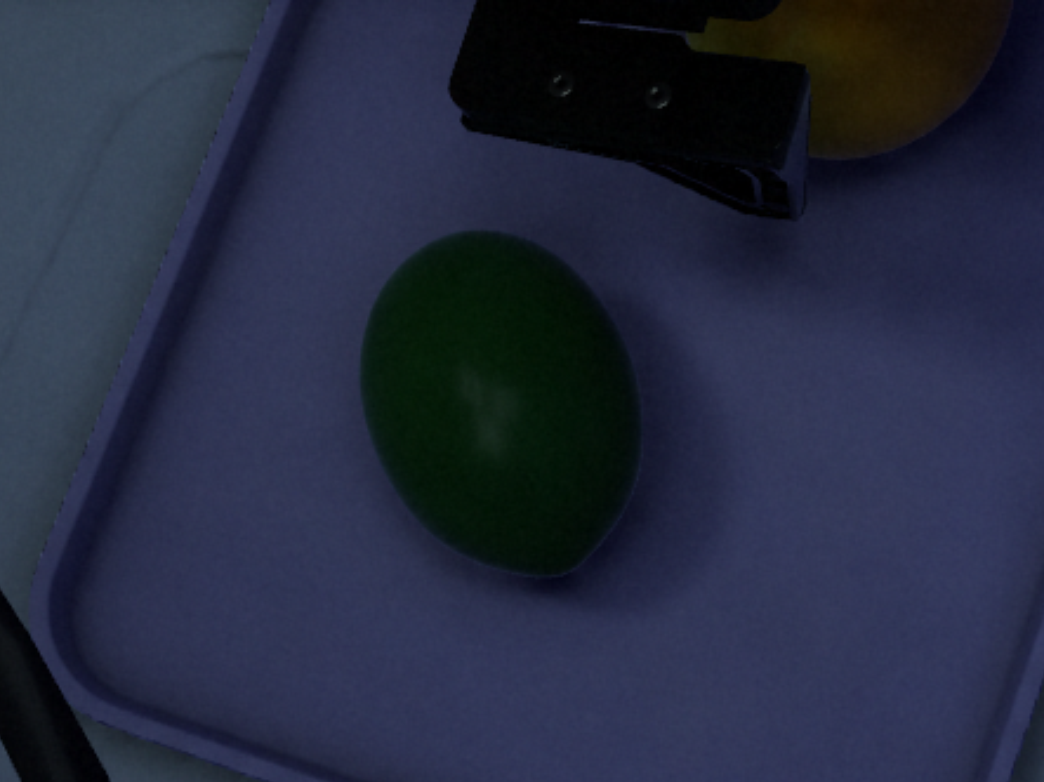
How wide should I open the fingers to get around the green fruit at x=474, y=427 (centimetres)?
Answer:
roughly 6.8 cm
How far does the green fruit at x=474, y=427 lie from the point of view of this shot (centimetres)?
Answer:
roughly 62.5 cm
